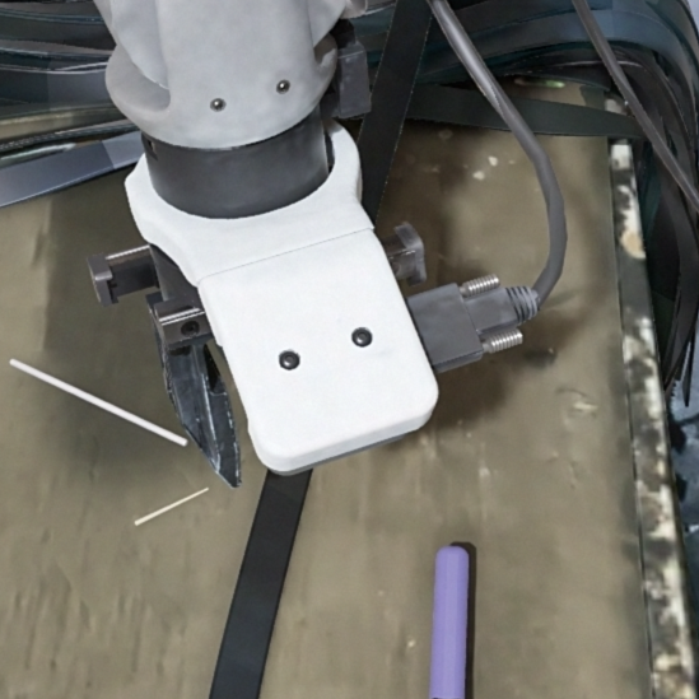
The surface at (352, 213) and the surface at (251, 674): which is further from the camera?
Answer:
surface at (251, 674)
Please give distance of the surface at (455, 582) from the black strap at (274, 521). Give it in millimeters. Number only.
Answer:
75
Along the viewing direction, how far away is the black strap at (274, 521), in millimeters? Number only.
Answer:
540
What's the camera's distance to the surface at (201, 26), in millimeters? Number only.
Answer:
363
Which one is more distant from the lens: the surface at (386, 157) or the surface at (534, 140)?
Answer:
surface at (386, 157)
Is the surface at (299, 121) out past 900 mm from the camera?
Answer:
no
How far into the scene is the surface at (455, 582), counting from the camera, in millimeters? Number only.
Answer:
499
